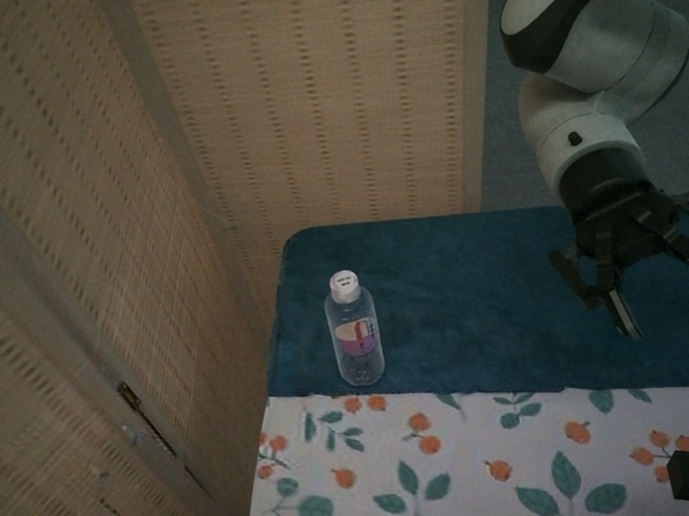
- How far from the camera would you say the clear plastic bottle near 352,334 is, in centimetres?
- About 62 cm.
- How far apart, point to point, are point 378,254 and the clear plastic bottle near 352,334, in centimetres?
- About 26 cm.
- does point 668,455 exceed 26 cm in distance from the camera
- Yep.
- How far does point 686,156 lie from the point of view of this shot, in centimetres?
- About 202 cm.
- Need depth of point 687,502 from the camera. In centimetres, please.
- About 56 cm.
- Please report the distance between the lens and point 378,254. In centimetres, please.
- About 86 cm.
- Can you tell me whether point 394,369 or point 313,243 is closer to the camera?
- Point 394,369.
